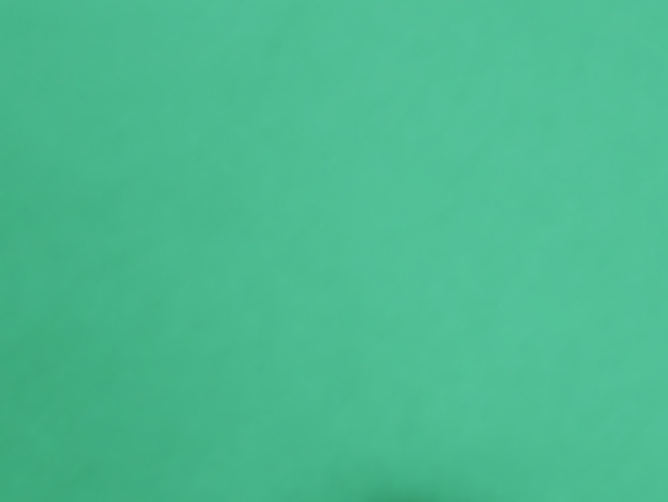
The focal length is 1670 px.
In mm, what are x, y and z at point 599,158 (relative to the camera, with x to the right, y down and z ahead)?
(40, -14, 253)

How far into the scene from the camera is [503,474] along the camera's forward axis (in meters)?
0.250

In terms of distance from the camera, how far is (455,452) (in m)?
0.251

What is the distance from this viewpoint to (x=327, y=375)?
0.837 ft

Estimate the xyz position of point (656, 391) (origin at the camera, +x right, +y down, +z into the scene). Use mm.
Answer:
(48, 21, 248)

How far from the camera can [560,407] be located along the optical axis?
25.0 cm

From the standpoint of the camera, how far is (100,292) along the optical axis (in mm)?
261

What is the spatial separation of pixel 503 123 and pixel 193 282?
5.4 centimetres

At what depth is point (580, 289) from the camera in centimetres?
25.1

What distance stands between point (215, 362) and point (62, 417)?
26 mm

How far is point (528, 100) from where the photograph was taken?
0.837ft

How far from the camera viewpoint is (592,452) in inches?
9.78

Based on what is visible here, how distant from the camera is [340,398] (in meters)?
0.254

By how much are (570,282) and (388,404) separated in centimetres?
3.3

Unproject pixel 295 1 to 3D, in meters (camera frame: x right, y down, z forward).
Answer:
(-0.006, -0.039, 0.261)
